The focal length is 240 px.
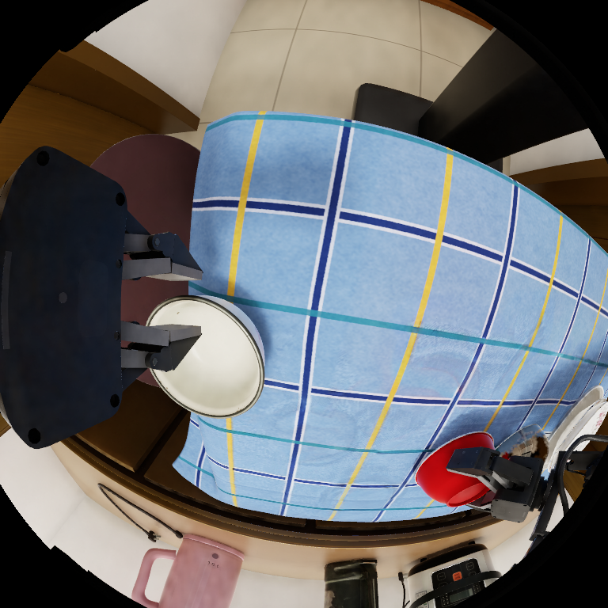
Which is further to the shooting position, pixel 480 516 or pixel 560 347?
pixel 480 516

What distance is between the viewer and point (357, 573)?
0.826 feet

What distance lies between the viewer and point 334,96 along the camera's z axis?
28.96 inches

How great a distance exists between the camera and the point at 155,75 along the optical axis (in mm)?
443

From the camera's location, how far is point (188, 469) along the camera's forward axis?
318 mm

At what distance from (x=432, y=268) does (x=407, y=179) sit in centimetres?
7.5

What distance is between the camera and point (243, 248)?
188 millimetres

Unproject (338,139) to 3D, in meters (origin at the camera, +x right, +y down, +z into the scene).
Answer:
(0.027, -0.128, 0.159)

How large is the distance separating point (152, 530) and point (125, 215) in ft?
2.631

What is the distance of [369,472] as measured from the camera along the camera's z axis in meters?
0.253

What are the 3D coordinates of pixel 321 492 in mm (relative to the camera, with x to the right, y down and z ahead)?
(24, 266, 271)

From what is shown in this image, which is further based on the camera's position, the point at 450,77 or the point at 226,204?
the point at 450,77

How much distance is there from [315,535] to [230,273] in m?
0.447

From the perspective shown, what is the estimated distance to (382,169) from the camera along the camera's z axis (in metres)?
0.162

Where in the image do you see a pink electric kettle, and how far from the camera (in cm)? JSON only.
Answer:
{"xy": [211, 560], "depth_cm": 25.5}

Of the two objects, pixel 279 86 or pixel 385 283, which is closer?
pixel 385 283

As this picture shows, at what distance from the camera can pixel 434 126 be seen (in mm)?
445
